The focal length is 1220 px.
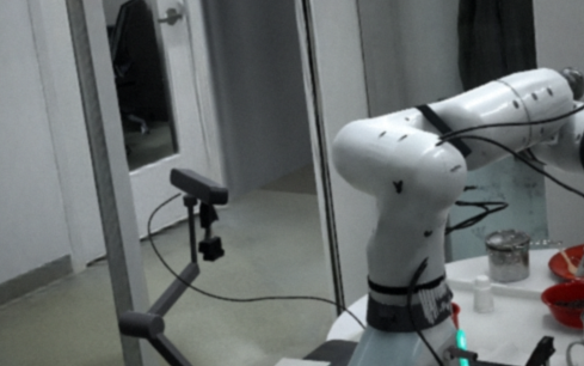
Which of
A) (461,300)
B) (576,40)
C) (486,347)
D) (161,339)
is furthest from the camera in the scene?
(576,40)

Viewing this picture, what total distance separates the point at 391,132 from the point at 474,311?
0.944m

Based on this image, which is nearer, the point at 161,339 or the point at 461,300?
the point at 161,339

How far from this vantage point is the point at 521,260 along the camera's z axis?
267.9 cm

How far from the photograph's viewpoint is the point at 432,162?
5.300 ft

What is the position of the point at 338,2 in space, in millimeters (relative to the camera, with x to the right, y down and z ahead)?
(142, -547, 3725)

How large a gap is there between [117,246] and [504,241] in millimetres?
1058

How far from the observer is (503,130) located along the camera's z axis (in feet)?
5.704

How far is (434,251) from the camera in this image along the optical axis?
1723mm

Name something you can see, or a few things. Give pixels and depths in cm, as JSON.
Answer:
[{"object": "red bowl", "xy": [564, 316], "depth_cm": 237.7}, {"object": "silver canister", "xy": [517, 262], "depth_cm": 267.6}, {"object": "white container", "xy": [481, 285], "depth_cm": 252.1}]

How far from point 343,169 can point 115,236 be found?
1.540 m

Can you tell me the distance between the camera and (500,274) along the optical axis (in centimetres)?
269.0

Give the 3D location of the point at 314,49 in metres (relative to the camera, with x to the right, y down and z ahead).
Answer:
(0.071, -0.419, 3.855)

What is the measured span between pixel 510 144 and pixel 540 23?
1.677 m

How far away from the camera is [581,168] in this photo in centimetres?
181.8

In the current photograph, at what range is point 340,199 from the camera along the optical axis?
3.937 meters

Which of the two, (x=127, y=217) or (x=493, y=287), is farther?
(x=127, y=217)

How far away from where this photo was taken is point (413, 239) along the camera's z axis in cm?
169.6
